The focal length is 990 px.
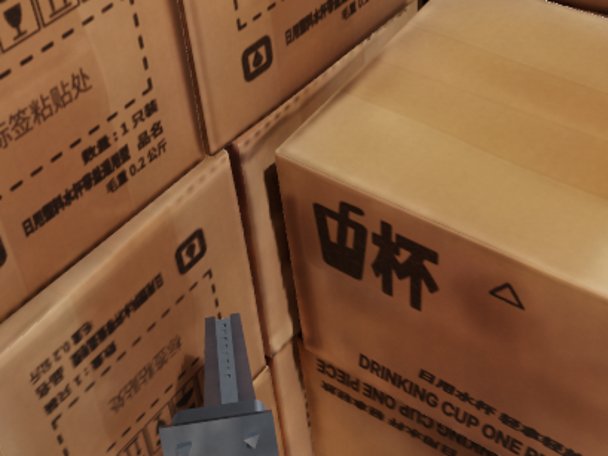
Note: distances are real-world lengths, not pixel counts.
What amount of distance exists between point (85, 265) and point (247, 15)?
0.10 metres

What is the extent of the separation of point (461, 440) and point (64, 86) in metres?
0.24

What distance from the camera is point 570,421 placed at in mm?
364

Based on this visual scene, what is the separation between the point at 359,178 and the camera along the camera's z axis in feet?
1.18

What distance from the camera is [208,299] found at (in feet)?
1.28

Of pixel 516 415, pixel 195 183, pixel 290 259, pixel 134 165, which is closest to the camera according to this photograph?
pixel 134 165

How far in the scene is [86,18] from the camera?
0.29m

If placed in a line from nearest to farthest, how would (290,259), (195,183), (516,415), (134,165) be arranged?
(134,165) → (195,183) → (516,415) → (290,259)

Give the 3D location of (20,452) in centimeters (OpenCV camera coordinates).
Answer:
(-9.5, 7.5, 32.5)

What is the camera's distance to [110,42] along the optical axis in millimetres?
304

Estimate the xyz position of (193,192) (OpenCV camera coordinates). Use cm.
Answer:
(-4.0, -1.3, 35.9)

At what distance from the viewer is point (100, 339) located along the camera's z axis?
341 mm

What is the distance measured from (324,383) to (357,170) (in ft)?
0.49

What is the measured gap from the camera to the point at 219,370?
1.062 ft

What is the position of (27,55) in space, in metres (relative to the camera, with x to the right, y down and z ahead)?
(-0.079, -0.049, 0.280)

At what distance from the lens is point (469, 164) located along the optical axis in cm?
35.8

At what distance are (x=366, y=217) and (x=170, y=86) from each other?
0.09m

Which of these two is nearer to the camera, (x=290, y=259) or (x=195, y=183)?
(x=195, y=183)

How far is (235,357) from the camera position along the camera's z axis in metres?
0.33

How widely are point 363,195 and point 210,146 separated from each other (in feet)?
0.19

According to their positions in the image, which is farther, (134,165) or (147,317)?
(147,317)

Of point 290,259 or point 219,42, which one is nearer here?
point 219,42
